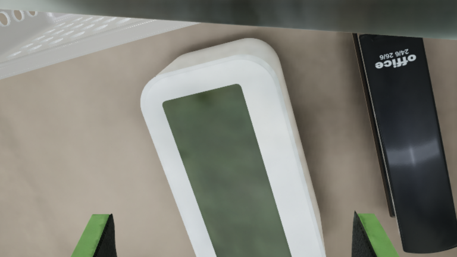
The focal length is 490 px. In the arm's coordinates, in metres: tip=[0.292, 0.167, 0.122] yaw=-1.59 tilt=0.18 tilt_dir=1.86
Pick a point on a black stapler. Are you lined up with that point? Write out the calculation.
Black stapler: at (404, 113)
Going straight down, the gripper lands at: (254, 145)
Error right in the picture ≈ 0.070 m
Error up in the picture ≈ 0.021 m
Picture right, in the arm's axes = (cos(yaw), sin(yaw)) = (cos(-1.59), sin(-1.59)) = (-0.019, -1.000)
Picture up, in the arm's axes = (-sin(yaw), cos(yaw)) = (1.000, -0.019)
Move = error right × picture right + error up × picture up = 0.070 × (-0.019, -1.000) + 0.021 × (1.000, -0.019) = (0.020, -0.070) m
New position = tip + move = (0.292, 0.167) + (0.020, -0.070) = (0.312, 0.097) m
Distance to move = √(0.020² + (-0.070)²) = 0.073 m
Lined up (within 0.02 m)? 0.073 ≥ 0.02, so no
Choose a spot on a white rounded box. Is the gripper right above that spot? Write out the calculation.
White rounded box: at (236, 199)
Going straight down, the gripper lands at: (254, 145)
Error right in the picture ≈ -0.009 m
Error up in the picture ≈ -0.032 m
Picture right, in the arm's axes = (cos(yaw), sin(yaw)) = (cos(-1.59), sin(-1.59)) = (-0.019, -1.000)
Picture up, in the arm's axes = (-sin(yaw), cos(yaw)) = (1.000, -0.019)
Move = error right × picture right + error up × picture up = -0.009 × (-0.019, -1.000) + (-0.032) × (1.000, -0.019) = (-0.032, 0.010) m
New position = tip + move = (0.292, 0.167) + (-0.032, 0.010) = (0.260, 0.177) m
Distance to move = √((-0.032)² + 0.010²) = 0.034 m
Lined up (within 0.02 m)? 0.034 ≥ 0.02, so no
